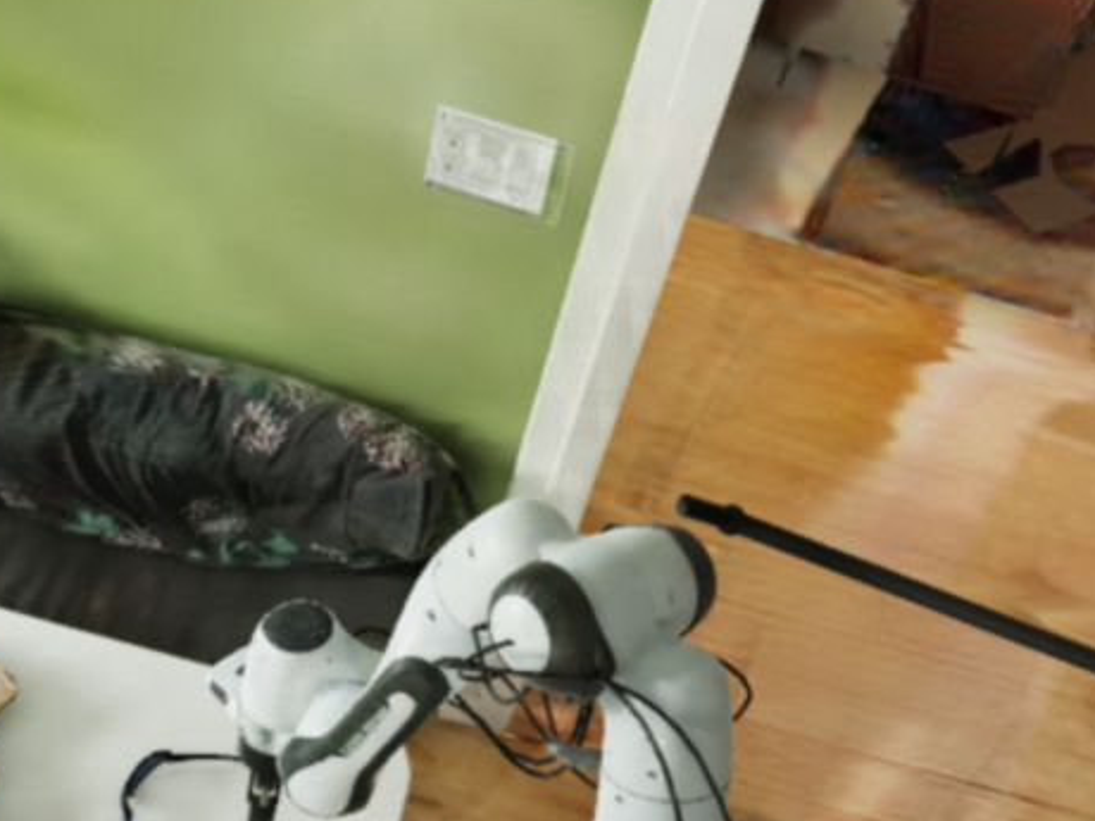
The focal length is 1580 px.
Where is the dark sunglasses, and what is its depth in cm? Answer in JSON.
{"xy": [127, 817], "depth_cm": 176.8}
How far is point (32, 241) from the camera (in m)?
2.292
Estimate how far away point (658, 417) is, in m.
3.445
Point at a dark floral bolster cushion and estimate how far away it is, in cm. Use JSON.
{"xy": [374, 481], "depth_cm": 225.0}
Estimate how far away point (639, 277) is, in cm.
206.4
